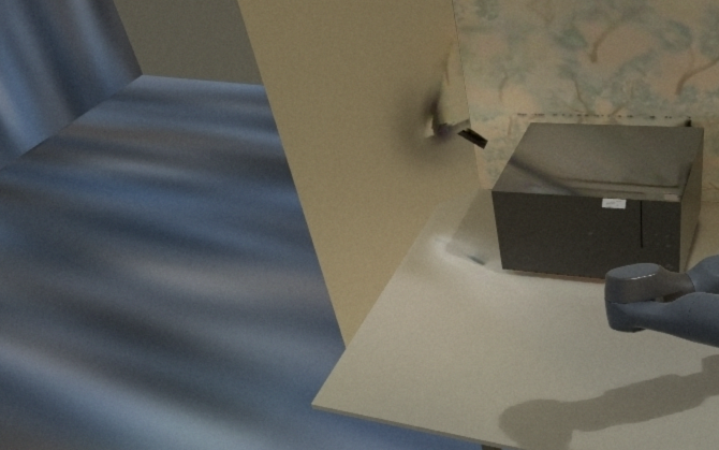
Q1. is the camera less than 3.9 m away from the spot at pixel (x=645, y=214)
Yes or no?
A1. Yes

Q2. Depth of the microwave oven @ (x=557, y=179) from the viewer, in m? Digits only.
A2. 2.13

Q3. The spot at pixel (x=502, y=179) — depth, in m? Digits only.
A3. 2.19

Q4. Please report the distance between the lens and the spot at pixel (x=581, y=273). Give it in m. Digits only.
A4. 2.19

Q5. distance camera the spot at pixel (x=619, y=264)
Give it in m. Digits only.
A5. 2.12

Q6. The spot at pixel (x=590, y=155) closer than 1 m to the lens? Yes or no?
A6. No

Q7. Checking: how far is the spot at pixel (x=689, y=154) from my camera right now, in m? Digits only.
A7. 2.10

